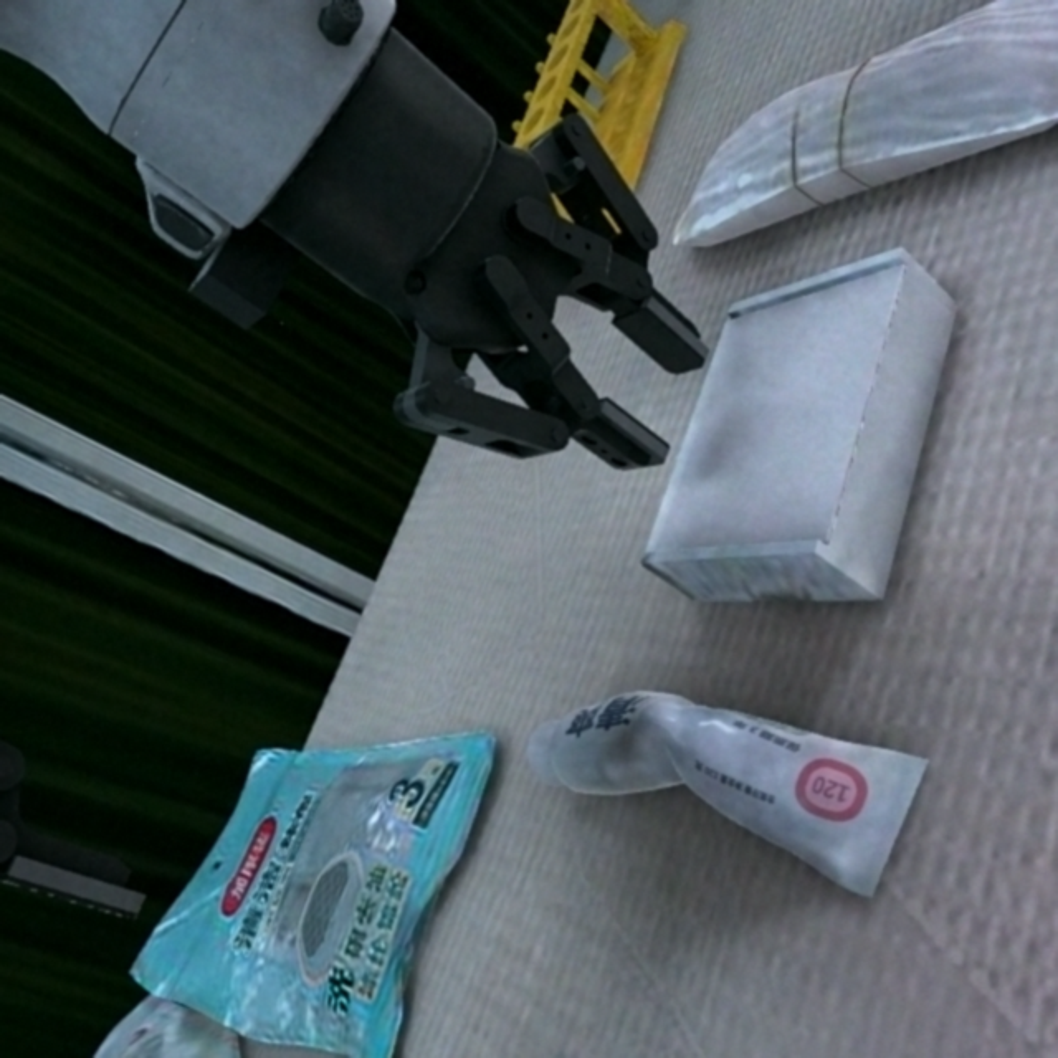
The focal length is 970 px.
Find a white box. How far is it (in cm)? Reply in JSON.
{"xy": [795, 473], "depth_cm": 36.2}
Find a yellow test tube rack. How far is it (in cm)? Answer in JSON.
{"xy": [617, 113], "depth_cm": 75.0}
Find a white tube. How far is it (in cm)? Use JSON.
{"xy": [774, 787], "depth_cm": 32.2}
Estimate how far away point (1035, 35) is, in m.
0.393
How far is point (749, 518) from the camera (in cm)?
37.0
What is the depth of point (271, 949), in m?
0.537
